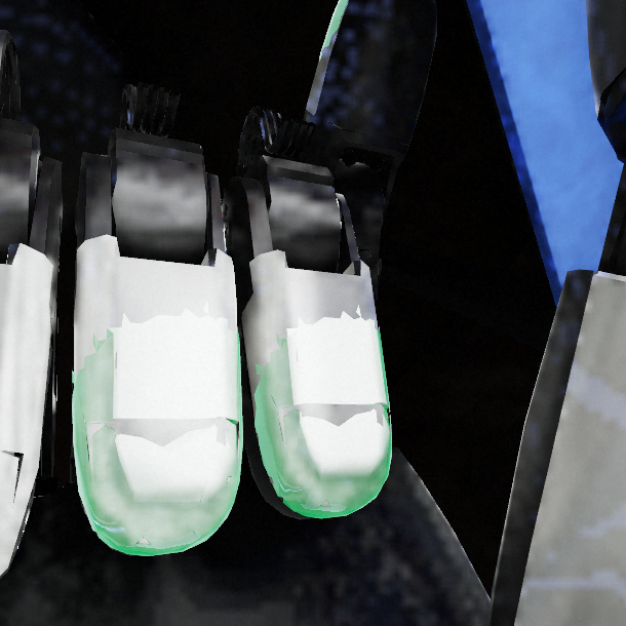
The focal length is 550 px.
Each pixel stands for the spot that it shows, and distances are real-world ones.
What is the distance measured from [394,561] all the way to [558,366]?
54mm

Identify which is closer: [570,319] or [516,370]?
[570,319]

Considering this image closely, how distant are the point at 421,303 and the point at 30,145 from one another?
97.3 cm

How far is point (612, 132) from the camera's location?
0.200 ft

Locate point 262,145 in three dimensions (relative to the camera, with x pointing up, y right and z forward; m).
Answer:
(0.029, -0.009, 0.102)

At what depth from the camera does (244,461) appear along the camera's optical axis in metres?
0.10

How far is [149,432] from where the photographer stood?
0.173 ft

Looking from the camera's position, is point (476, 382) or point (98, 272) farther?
point (476, 382)

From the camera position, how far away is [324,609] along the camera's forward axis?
0.08m

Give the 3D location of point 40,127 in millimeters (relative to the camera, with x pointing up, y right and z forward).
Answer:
(159, -237, 516)

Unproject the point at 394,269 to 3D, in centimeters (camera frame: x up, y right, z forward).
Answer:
(5.0, 9.9, 66.5)

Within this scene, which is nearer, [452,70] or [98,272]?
[98,272]

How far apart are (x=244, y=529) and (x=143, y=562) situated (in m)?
0.02

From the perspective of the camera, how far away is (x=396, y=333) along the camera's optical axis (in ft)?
3.30

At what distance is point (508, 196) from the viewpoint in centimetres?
101.8

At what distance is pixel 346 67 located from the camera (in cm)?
10.1

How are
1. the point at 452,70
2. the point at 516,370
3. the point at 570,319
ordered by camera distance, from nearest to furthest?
the point at 570,319
the point at 516,370
the point at 452,70

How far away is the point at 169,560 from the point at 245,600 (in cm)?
1.2

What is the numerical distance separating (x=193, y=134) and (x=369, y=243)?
73.7cm

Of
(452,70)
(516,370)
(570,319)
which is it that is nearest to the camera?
(570,319)

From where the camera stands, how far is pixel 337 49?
0.340 ft

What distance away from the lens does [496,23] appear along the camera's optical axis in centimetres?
8.3

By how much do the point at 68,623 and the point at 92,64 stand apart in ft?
1.78
